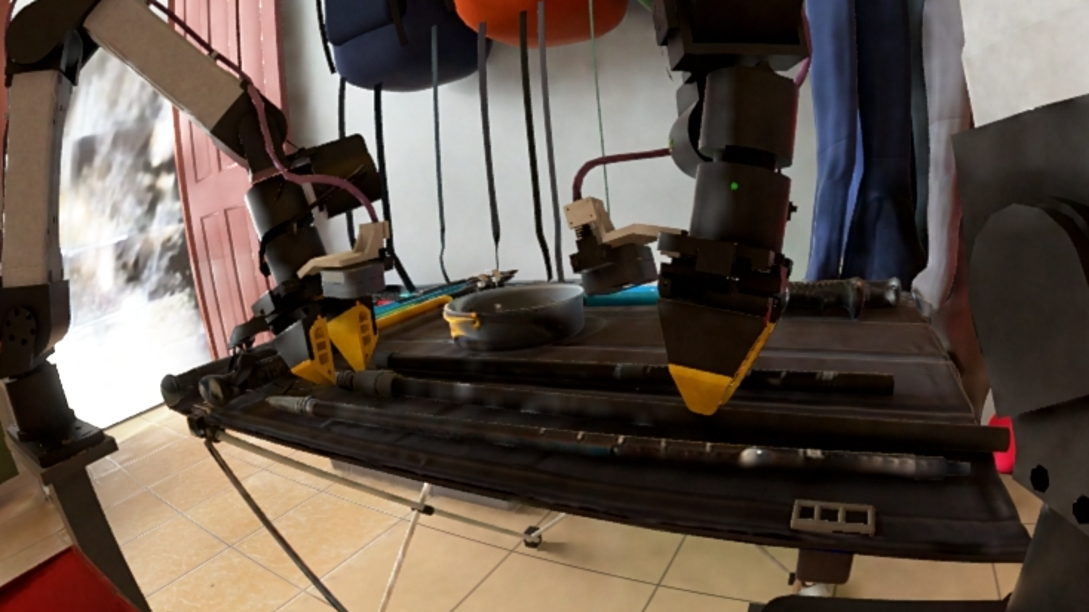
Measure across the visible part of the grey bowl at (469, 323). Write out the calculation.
True span ~ 13.9 cm
Edge pixels: (451, 327), (582, 308)
Span in the image = sqrt((582 - 451)**2 + (327 - 308)**2) = 132 px
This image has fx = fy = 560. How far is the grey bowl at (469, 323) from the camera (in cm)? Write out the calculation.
Depth = focal length * true span / span in the image = 560 * 13.9 / 132 = 59.0 cm
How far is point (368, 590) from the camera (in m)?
0.945
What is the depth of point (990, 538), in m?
0.185
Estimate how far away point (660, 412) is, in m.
0.340
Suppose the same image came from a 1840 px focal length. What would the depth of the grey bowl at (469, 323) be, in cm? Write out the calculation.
Depth = focal length * true span / span in the image = 1840 * 13.9 / 132 = 193.8 cm
